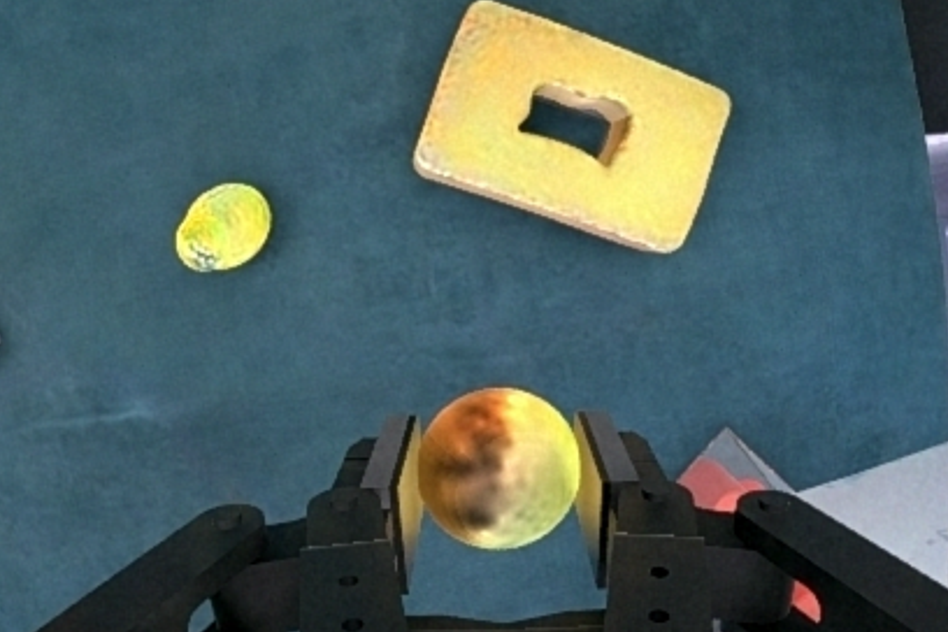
280 mm forward along the gripper axis — would that still leave it short of the yellow sponge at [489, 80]?
[A] No [B] Yes
[A] No
Work out where to send the fingers, relative to themselves, to reach the yellow toy lemon.
[A] 94 mm right, then 37 mm up, then 127 mm forward [B] 94 mm right, then 37 mm down, then 127 mm forward [C] 94 mm left, then 37 mm up, then 127 mm forward [D] 94 mm left, then 37 mm down, then 127 mm forward
[C] 94 mm left, then 37 mm up, then 127 mm forward
vertical gripper-frame offset to the yellow sponge?
[A] 89 mm down [B] 89 mm up
[B] 89 mm up
